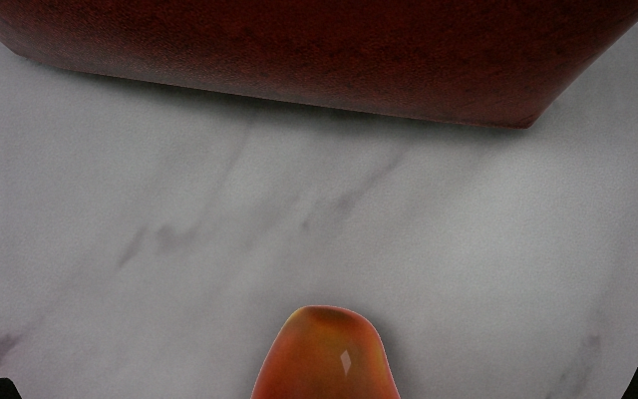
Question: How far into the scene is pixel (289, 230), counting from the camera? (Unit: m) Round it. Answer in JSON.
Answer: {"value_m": 0.19}

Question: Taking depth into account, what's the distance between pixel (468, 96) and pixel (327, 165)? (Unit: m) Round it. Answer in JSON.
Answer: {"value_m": 0.08}

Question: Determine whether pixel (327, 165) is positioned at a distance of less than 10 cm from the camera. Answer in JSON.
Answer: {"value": false}

